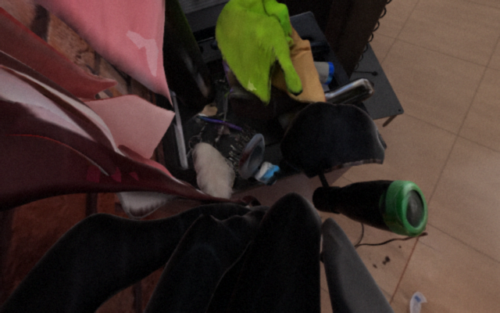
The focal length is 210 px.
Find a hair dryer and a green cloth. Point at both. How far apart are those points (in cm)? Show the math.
Hair dryer: at (409, 203), depth ~ 28.4 cm
Green cloth: at (255, 30), depth ~ 31.0 cm
Gap in the image plane ~ 32.6 cm
Depth gap = 31.0 - 28.4 = 2.6 cm
Straight-line distance = sqrt(gap in the image plane**2 + depth gap**2) = sqrt(32.6**2 + 2.6**2) = 32.7 cm
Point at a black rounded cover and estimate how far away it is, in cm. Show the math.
Location: (306, 151)
Edges: (323, 101), (336, 170)
Apparent size = sqrt((336 - 323)**2 + (170 - 101)**2) = 70 px
Actual size ~ 9.0 cm
Distance = focal length * actual size / apparent size = 210 * 9.0 / 70 = 27.0 cm
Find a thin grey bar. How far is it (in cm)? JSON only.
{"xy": [185, 165], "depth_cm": 39.5}
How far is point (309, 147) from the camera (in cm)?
25.8
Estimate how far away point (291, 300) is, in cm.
8.6
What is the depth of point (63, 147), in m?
0.077
